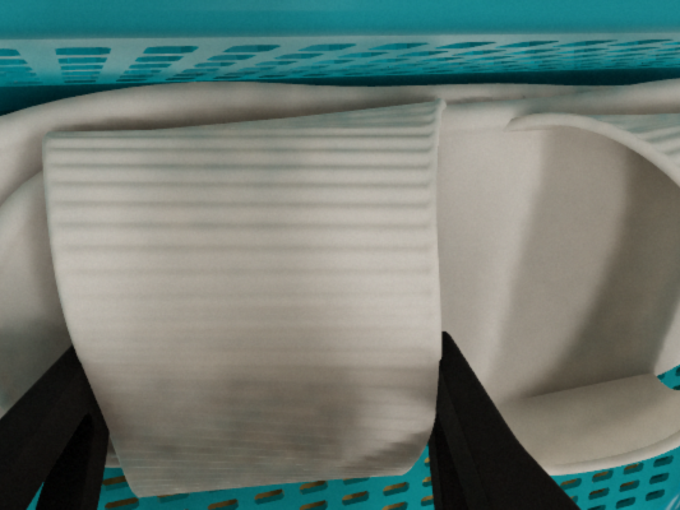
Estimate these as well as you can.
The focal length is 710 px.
(1) Estimate how far from the lens the spot at x=303, y=244 is.
(a) 8.3 cm
(b) 11.9 cm
Solution: (b) 11.9 cm
(2) Not the pixel distance, the real one: how far is the spot at x=303, y=244 from the spot at x=124, y=304?
(a) 5.6 cm
(b) 3.1 cm
Solution: (b) 3.1 cm
(3) How far is the spot at x=124, y=304 from me, looking through this camera?
(a) 47.4 cm
(b) 11.5 cm
(c) 23.3 cm
(d) 96.2 cm
Solution: (b) 11.5 cm
(4) Please give distance of the spot at x=49, y=86 from the spot at x=472, y=473.
(a) 8.4 cm
(b) 12.1 cm
Solution: (b) 12.1 cm
